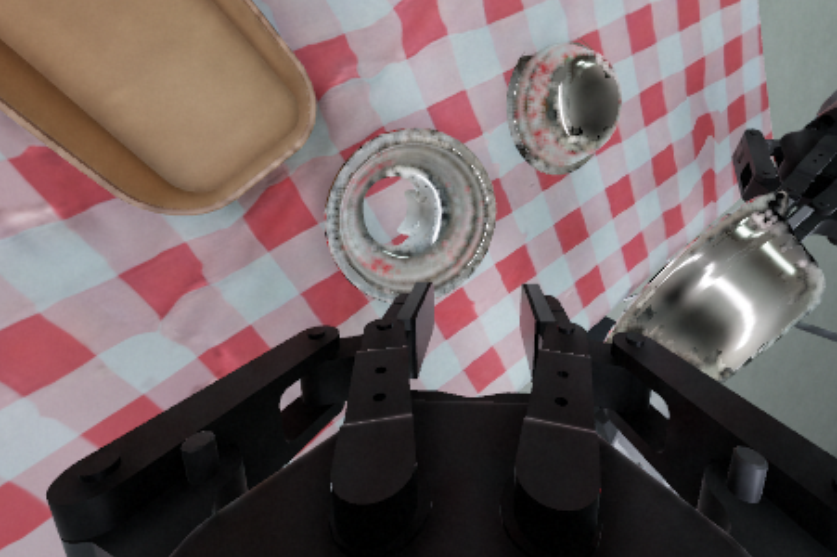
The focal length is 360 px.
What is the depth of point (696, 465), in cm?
7.6
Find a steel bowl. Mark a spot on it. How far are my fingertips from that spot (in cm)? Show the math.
Where the fingertips would meet: at (477, 311), depth ≈ 14.8 cm
Steel bowl: at (459, 234), depth ≈ 31.2 cm
Ahead = object depth - fingertip depth = 31.2 - 14.8 = 16.4 cm
Right of the fingertips ≈ -1.4 cm
Down from the fingertips ≈ -3.1 cm
Distance = √(ahead² + right² + down²) = √(16.4² + (-1.4)² + (-3.1)²) = 16.7 cm
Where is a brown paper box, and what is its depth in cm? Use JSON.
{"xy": [112, 78], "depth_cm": 20.1}
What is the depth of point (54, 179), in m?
0.204
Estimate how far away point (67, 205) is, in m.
0.208
